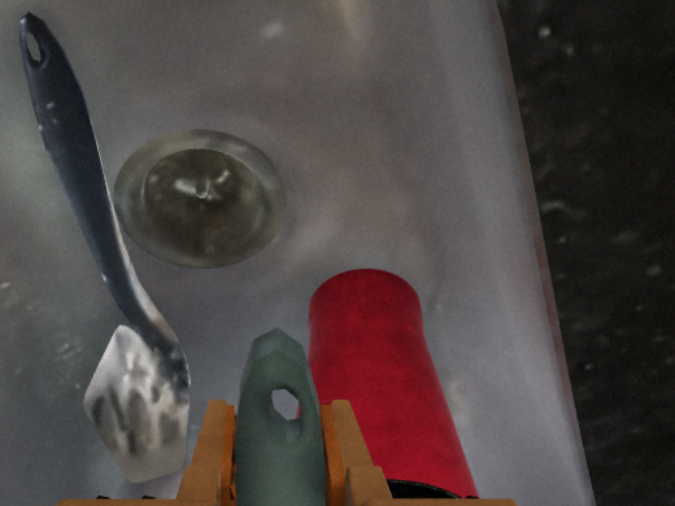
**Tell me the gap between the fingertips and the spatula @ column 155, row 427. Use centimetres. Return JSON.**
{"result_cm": 26.8}

